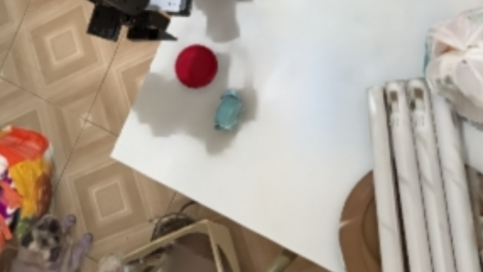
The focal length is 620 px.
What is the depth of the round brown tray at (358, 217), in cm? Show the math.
Real size ≈ 7.6 cm
Edges: (339, 247), (379, 243)
Size in pixels = √((379 − 339)² + (247 − 243)²) = 40 px
Distance = focal length × real size ÷ size in pixels = 620 × 7.6 ÷ 40 = 117.8 cm
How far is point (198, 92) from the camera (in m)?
1.365
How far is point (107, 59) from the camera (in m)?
2.291
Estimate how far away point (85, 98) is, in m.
2.303
